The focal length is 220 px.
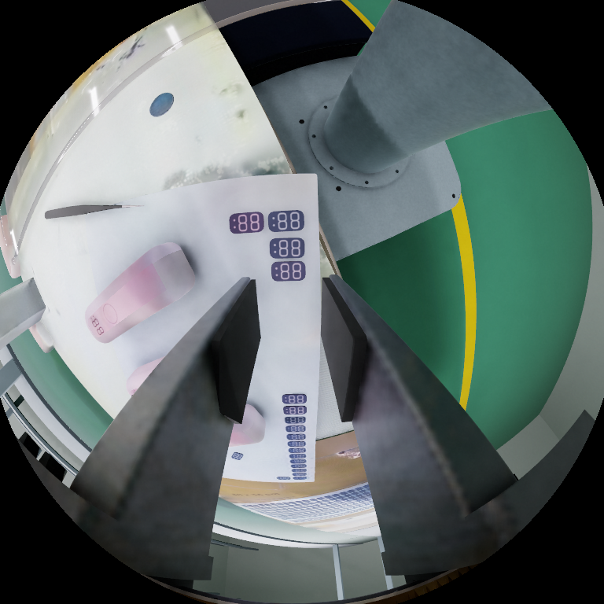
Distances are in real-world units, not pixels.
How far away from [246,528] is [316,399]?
2.958 ft

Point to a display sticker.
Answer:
(240, 221)

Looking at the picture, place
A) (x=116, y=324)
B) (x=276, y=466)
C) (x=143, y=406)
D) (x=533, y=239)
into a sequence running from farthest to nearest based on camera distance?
1. (x=533, y=239)
2. (x=276, y=466)
3. (x=116, y=324)
4. (x=143, y=406)

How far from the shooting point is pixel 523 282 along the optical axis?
93.3 centimetres

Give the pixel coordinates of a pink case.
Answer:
[108,316]

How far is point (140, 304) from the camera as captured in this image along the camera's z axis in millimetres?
92

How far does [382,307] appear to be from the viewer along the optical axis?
0.952 m

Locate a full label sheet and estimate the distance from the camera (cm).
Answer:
[300,506], 27.8 cm

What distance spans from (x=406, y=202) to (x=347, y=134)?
0.849ft

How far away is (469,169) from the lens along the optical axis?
69.2cm

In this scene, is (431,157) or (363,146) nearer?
(363,146)

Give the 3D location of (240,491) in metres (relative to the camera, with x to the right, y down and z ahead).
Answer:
(-0.097, 0.297, 0.242)

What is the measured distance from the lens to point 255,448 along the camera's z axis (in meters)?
0.179

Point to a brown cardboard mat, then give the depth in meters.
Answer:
(335, 469), 0.209 meters

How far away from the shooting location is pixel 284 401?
0.491ft

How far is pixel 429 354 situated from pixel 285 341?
1.242m

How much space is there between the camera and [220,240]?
106 mm

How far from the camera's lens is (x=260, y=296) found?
119mm

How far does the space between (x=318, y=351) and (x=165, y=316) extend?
0.101 metres

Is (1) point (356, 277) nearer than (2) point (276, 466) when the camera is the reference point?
No

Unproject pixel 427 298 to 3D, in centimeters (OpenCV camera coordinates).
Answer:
(61.2, -1.7, 94.5)

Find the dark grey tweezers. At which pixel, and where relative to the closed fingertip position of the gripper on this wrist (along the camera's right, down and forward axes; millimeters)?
(86, 209), offset (-136, -63, -13)
